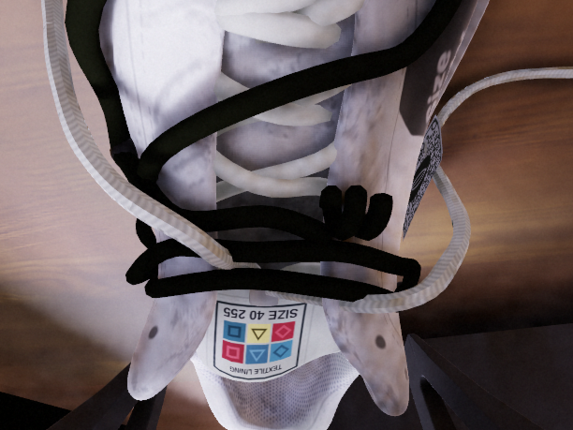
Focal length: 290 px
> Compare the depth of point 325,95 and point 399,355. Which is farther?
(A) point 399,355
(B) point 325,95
(A) point 399,355
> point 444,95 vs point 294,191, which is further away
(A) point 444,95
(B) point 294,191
(A) point 444,95
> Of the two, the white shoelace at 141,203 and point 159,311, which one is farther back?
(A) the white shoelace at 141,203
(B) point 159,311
(B) point 159,311
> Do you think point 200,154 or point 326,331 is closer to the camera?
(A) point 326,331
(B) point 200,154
(B) point 200,154
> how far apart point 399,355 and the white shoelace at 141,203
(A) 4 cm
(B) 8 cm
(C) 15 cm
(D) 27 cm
(B) 8 cm
